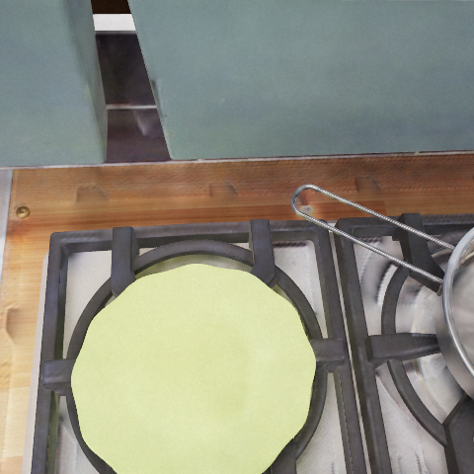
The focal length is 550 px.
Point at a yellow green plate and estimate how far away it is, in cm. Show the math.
Location: (219, 400)
Edges: (73, 368), (316, 368)
Apparent size = 316 - 73 = 243 px
Actual size ≈ 9.8 cm
Distance from the camera = focal length × actual size / apparent size = 550 × 9.8 / 243 = 22.2 cm
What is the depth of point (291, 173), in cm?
31.5
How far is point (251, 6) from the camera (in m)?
0.156
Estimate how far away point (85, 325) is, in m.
0.242
